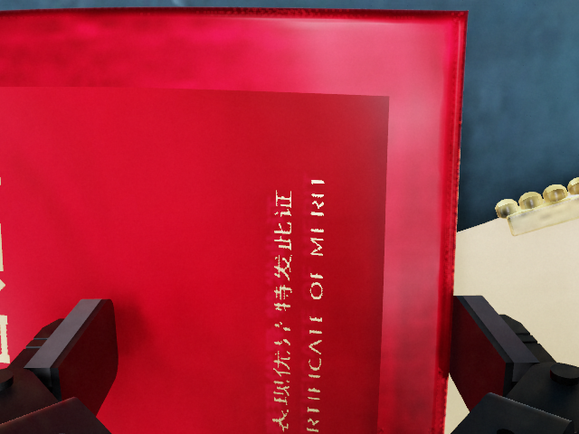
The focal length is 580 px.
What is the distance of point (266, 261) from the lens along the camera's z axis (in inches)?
5.85

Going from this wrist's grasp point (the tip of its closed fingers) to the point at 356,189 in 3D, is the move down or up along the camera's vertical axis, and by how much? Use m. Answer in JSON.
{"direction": "up", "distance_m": 0.035}

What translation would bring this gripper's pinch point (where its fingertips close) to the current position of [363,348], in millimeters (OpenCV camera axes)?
(21, 5, -8)

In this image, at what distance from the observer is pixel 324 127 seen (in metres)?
0.141

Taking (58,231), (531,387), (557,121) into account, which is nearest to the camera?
(531,387)

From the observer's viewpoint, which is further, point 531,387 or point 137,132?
point 137,132

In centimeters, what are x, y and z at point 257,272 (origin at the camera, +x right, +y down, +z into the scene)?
(-0.8, 1.4, 14.9)

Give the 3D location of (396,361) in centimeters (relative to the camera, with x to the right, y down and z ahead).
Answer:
(2.7, 3.6, 14.7)

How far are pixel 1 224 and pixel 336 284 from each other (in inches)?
3.67

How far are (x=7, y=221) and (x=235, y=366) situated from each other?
0.074 m

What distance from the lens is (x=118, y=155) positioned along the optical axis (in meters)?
0.151

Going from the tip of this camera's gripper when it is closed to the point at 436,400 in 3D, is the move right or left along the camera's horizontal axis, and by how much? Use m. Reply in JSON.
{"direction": "right", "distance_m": 0.039}

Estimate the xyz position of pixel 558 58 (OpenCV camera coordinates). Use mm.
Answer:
(83, -49, 181)

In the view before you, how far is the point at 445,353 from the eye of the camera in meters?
0.145

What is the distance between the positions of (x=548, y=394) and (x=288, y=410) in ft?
0.239

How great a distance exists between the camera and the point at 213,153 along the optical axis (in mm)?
147

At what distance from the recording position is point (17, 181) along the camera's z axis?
6.20 inches

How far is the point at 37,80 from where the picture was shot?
153 millimetres

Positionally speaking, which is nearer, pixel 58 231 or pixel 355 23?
pixel 355 23

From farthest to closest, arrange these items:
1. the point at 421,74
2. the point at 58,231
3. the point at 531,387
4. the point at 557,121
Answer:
the point at 557,121 > the point at 58,231 > the point at 421,74 > the point at 531,387

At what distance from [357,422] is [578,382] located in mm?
63

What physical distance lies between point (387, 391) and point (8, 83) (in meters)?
0.127

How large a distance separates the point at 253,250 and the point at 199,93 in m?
0.041

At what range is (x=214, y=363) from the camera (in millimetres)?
155

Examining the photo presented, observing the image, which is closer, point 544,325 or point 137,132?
point 137,132

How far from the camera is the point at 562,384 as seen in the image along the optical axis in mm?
103

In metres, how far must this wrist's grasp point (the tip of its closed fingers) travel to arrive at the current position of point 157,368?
0.036
